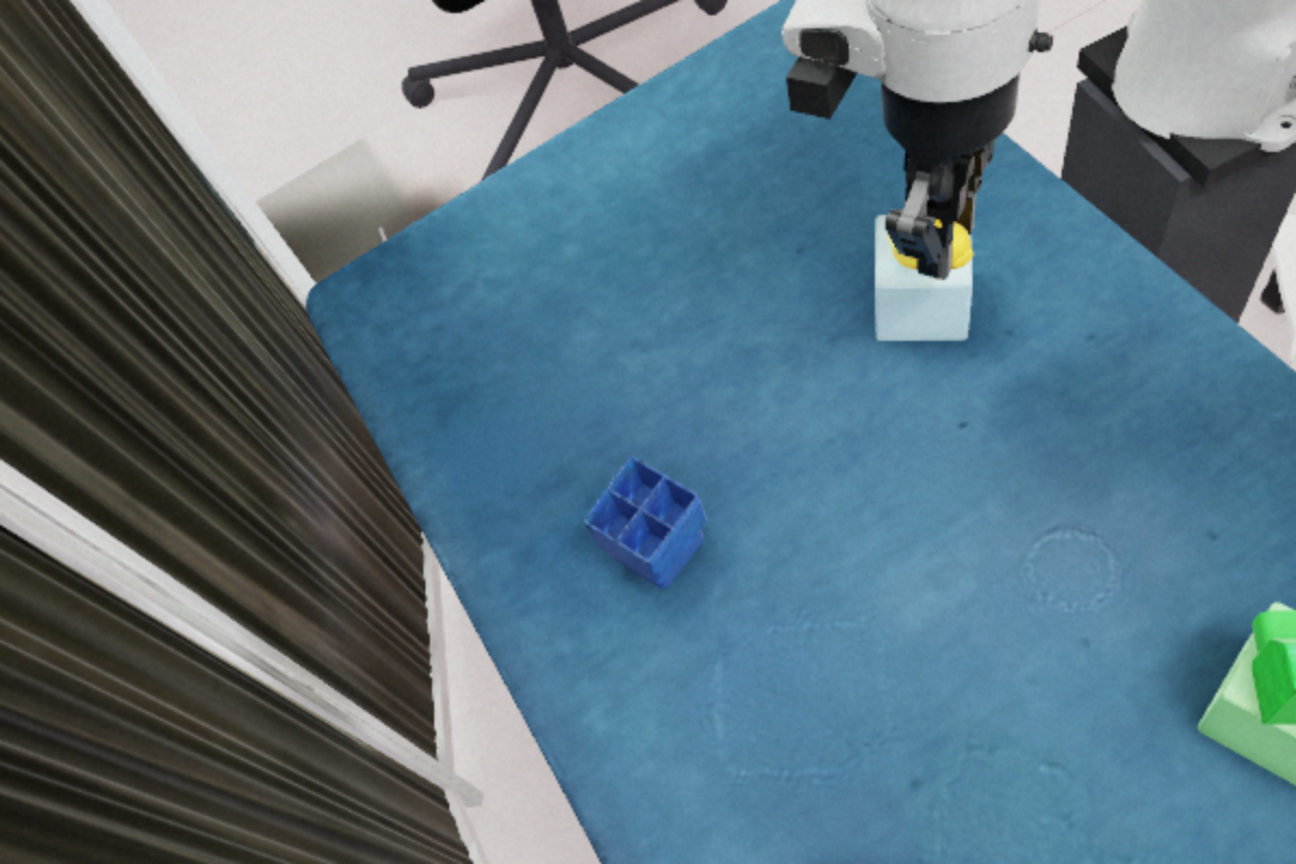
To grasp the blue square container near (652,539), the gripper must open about 8.2 centimeters.
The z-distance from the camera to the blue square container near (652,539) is 81.3 centimeters.
